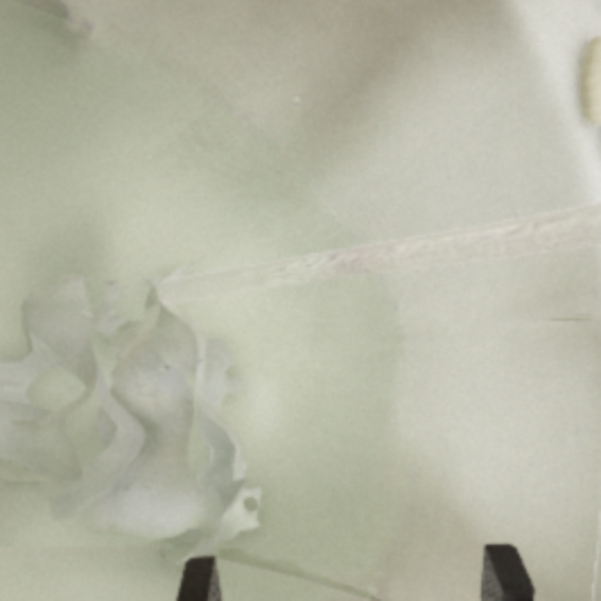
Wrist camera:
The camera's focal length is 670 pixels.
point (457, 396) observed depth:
39.6cm
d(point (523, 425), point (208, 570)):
26.4cm
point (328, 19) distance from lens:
30.2cm
